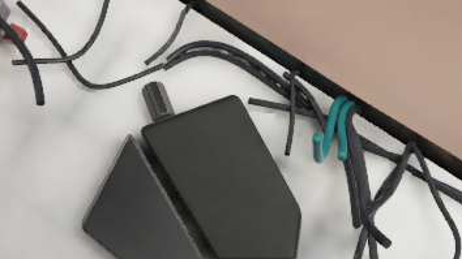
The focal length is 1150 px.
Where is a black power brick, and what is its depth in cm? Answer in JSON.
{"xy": [225, 193], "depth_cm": 68.7}
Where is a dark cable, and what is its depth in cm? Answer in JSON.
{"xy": [103, 14], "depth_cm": 71.7}
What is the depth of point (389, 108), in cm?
71.1
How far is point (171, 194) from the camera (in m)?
0.711
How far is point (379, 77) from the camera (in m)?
0.715
